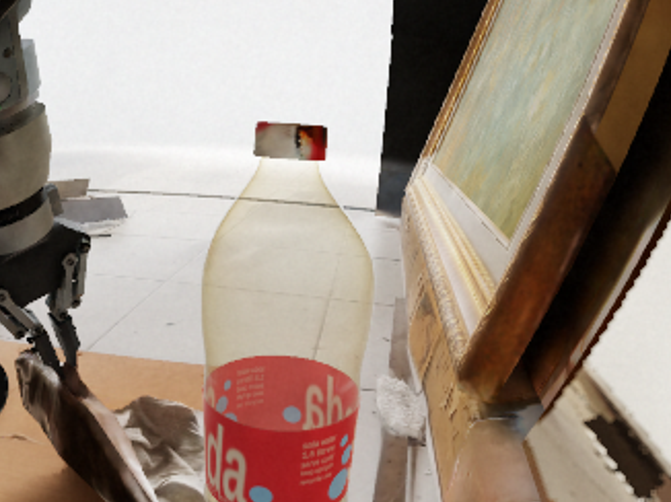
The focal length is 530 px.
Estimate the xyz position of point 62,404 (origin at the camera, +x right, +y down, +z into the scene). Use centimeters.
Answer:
(-20.8, 11.3, 35.0)

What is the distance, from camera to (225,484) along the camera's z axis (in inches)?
9.59

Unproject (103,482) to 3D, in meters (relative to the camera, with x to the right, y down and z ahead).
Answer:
(-0.165, 0.161, 0.321)

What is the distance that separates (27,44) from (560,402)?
0.405m

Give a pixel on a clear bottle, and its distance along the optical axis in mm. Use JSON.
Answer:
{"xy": [289, 381], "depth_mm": 223}

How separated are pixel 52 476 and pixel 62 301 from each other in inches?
7.74

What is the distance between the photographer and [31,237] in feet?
0.910

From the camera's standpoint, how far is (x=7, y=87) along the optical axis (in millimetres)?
206

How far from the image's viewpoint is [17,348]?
2.020 feet

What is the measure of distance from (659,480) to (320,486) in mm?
173

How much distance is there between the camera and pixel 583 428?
0.296 m

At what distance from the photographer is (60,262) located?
12.35 inches

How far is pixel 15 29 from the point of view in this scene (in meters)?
0.197

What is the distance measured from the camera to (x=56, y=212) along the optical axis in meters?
0.305

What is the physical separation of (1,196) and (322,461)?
8.74 inches
